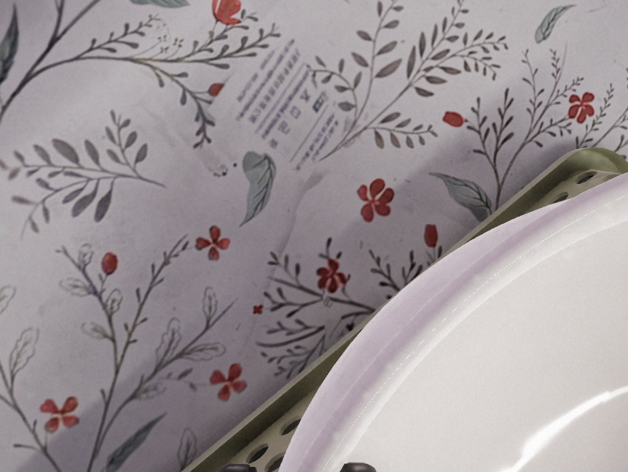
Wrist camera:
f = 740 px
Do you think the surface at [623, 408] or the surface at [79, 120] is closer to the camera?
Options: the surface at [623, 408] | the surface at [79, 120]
the surface at [623, 408]
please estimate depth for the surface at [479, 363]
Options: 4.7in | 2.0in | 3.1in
4.7in
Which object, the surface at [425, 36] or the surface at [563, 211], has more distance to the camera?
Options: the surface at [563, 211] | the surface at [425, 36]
the surface at [425, 36]
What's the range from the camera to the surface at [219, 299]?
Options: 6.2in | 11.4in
11.4in
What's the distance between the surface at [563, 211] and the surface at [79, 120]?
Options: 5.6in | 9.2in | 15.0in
9.2in
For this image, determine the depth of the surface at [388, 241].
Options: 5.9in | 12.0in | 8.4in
12.0in
